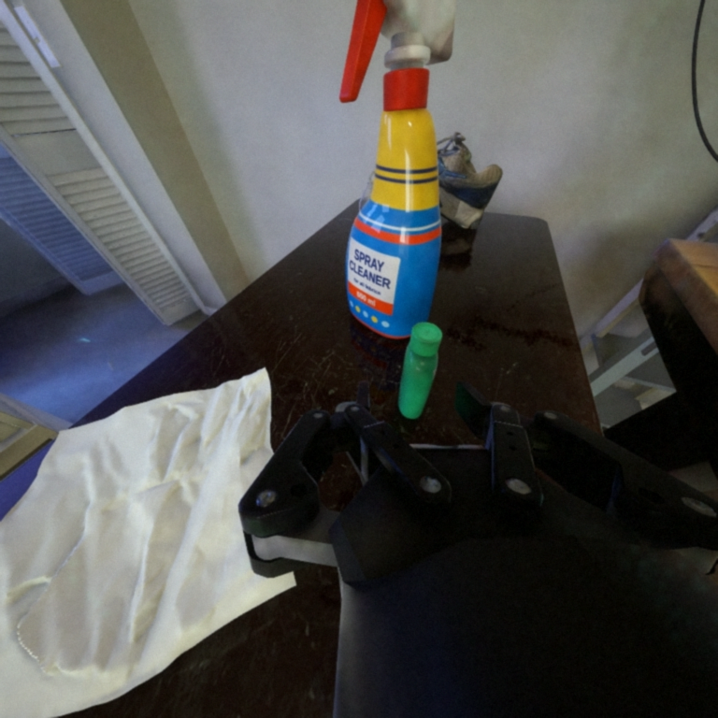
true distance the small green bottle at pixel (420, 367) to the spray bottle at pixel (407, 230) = 12cm
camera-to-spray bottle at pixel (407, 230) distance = 20cm
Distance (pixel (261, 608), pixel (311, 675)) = 4cm
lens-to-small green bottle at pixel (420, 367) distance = 17cm
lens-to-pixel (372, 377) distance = 26cm
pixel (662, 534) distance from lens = 6cm
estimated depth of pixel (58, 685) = 13cm
